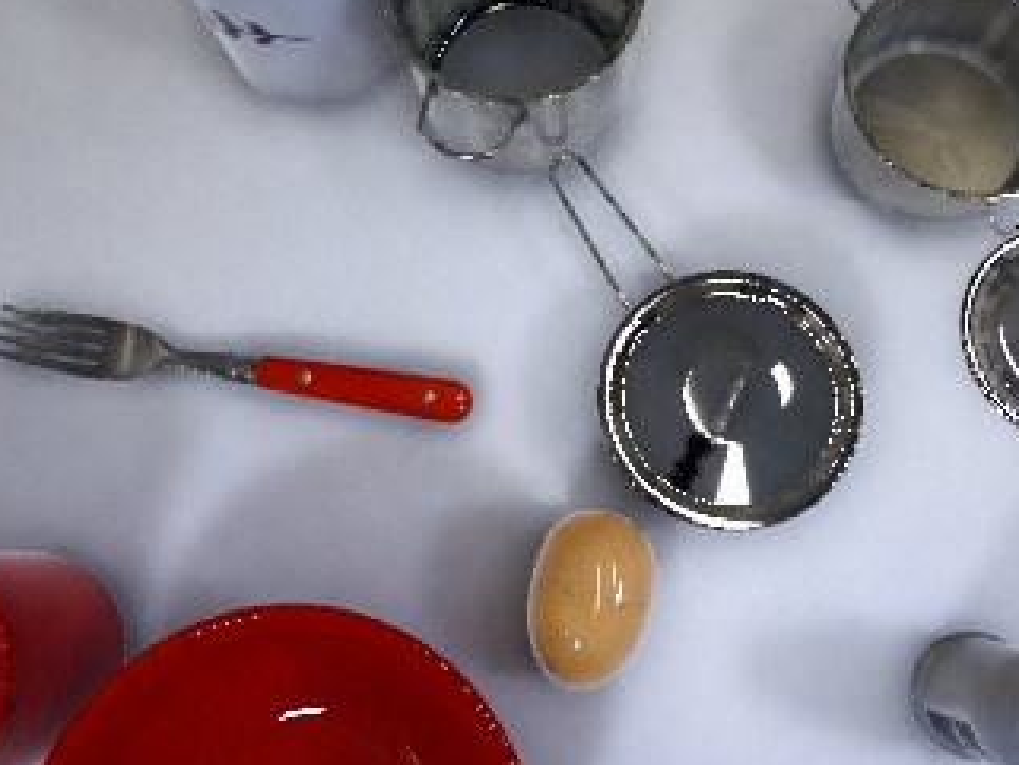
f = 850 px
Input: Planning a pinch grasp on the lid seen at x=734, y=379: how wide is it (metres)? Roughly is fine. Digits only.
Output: 0.10
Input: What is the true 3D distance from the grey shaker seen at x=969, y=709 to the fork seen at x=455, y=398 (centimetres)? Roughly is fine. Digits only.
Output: 21
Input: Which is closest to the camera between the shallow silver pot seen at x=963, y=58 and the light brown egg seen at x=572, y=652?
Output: light brown egg
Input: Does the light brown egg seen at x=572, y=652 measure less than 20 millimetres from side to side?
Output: nope
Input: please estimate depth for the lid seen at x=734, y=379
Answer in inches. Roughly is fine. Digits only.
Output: 13
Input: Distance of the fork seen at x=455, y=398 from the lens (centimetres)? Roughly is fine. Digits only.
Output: 33
